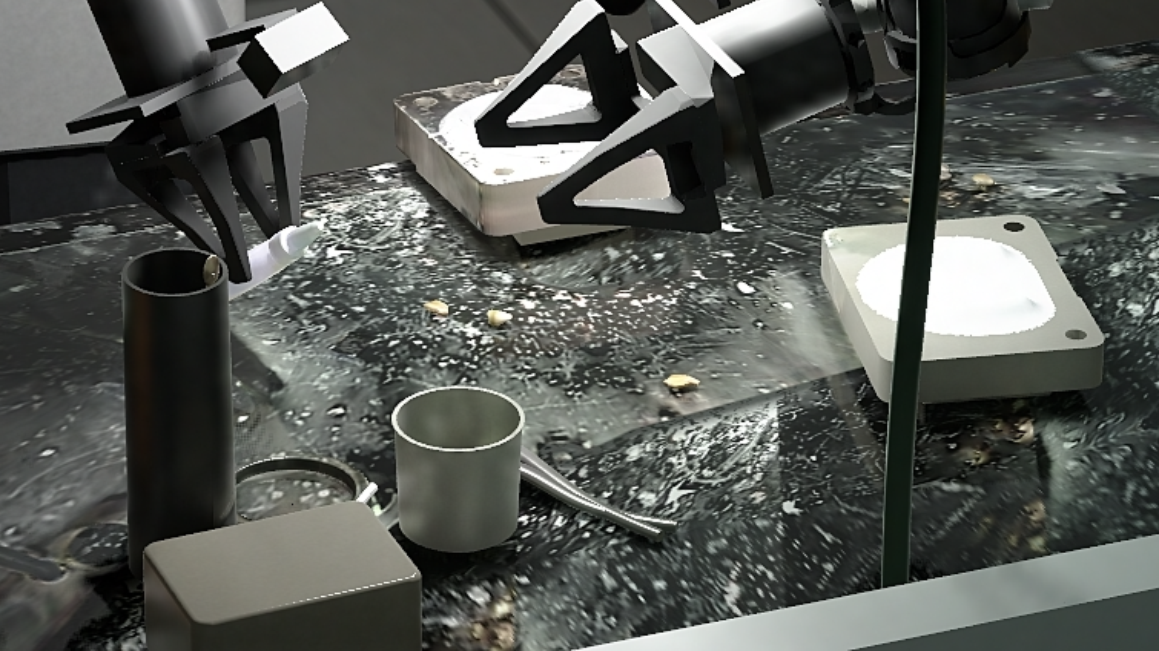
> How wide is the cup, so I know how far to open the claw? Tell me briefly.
Something like 0.2ft.
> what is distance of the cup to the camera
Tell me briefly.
The depth is 7.5ft.
